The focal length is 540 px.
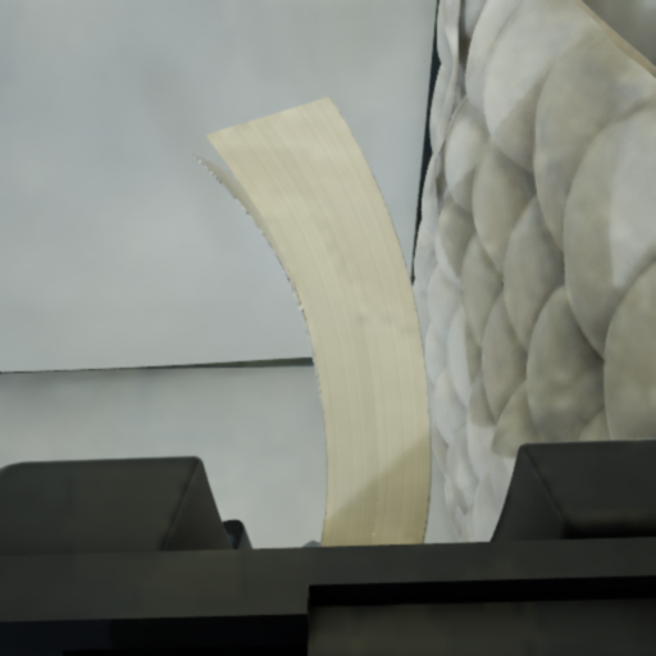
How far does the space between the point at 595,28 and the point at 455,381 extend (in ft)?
0.872

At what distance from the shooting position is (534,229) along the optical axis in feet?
0.841

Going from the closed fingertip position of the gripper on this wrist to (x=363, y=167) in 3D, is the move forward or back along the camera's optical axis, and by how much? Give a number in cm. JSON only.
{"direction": "back", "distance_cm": 3.1}

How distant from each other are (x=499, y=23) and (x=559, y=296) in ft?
0.530

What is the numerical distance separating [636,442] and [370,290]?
7.9cm

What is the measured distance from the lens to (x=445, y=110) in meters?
0.357

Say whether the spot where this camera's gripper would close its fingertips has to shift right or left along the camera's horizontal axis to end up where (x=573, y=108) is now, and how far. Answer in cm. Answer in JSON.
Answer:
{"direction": "right", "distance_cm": 8.4}

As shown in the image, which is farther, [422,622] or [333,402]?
[333,402]

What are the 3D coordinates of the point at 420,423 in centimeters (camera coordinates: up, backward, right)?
(-2.1, -11.9, 2.0)

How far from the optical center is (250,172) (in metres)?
0.122

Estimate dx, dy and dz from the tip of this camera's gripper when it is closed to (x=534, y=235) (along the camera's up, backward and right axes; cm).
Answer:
(10.7, -10.4, 9.1)

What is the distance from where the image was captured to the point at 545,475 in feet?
0.143

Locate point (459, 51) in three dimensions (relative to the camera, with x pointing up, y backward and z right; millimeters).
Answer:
(181, -354, 86)

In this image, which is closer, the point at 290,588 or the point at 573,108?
the point at 290,588

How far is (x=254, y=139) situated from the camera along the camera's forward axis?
0.121 m

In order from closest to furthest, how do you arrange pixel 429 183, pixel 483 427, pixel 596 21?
pixel 596 21 < pixel 483 427 < pixel 429 183

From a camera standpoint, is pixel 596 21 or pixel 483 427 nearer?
pixel 596 21

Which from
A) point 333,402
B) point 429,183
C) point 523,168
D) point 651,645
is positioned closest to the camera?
point 651,645

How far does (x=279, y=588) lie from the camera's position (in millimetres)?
35

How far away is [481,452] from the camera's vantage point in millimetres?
354

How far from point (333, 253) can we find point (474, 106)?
25.4 centimetres

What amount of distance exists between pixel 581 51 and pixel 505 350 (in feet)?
0.487

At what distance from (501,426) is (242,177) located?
0.692 feet

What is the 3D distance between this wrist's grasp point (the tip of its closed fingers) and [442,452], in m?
0.361

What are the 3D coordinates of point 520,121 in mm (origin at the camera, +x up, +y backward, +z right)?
(98, -255, 91)

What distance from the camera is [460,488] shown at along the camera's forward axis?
15.95 inches

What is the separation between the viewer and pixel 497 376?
309 mm
